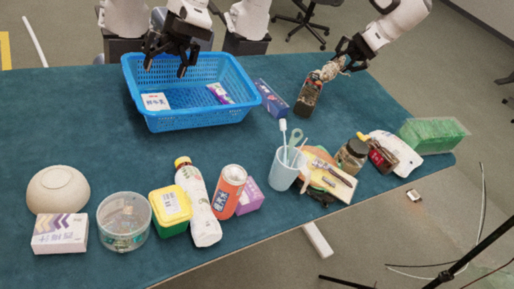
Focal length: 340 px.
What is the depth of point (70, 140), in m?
0.816
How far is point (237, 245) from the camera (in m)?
0.745
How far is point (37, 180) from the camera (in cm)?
66.2
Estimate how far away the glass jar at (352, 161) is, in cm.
95.0
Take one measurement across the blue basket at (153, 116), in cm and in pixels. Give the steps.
Physical span ≈ 35.0 cm
Edge pixels: (130, 94), (250, 79)
Span in the image = sqrt((250 - 130)^2 + (94 - 79)^2) = 121 px
